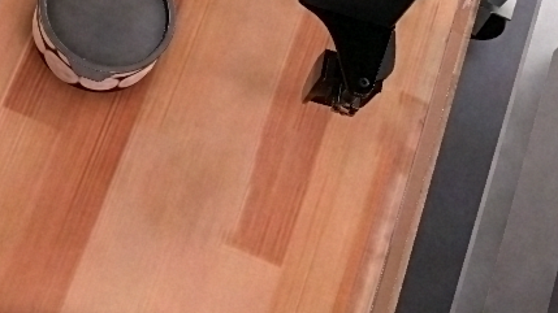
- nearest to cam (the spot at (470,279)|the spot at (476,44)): the spot at (470,279)
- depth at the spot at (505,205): 1179 mm
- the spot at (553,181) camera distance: 1108 mm
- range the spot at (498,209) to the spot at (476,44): 319 mm
